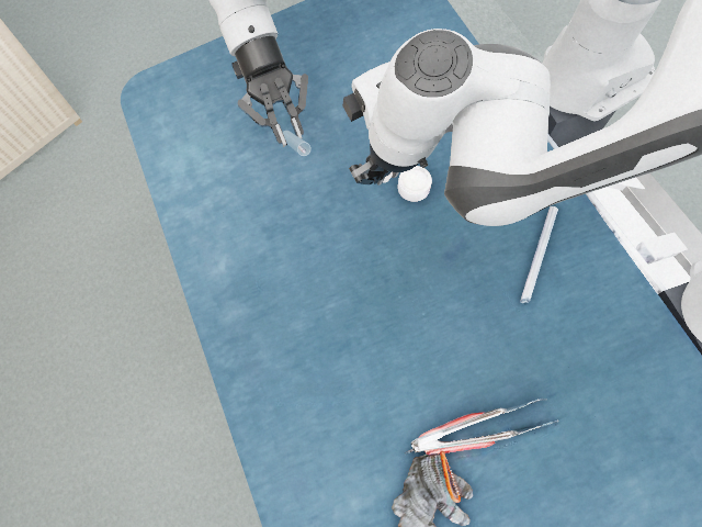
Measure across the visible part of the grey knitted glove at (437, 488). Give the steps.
Actual span ≈ 10.1 cm
Edge pixels: (403, 488), (471, 488)
Span in the image = 471 - 403 = 68 px
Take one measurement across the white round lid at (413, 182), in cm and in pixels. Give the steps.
Actual span ≈ 5.7 cm
Edge pixels: (399, 179), (430, 187)
Span in the image = √((430 - 399)² + (187 - 179)²) = 32 px
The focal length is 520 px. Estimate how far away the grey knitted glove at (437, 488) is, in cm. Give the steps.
Depth = focal length · actual span / span in the image = 520 · 10.1 / 68 = 77.2 cm
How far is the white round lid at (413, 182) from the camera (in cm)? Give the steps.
Depth = focal length · actual span / span in the image = 520 · 5.7 / 32 = 92.6 cm
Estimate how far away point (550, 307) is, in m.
0.878
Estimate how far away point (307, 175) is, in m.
1.018
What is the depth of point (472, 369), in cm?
85.6
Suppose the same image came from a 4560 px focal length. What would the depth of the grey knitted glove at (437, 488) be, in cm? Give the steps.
Depth = focal length · actual span / span in the image = 4560 · 10.1 / 68 = 677.3 cm
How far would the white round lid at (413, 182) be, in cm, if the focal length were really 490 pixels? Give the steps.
Depth = focal length · actual span / span in the image = 490 · 5.7 / 32 = 87.3 cm
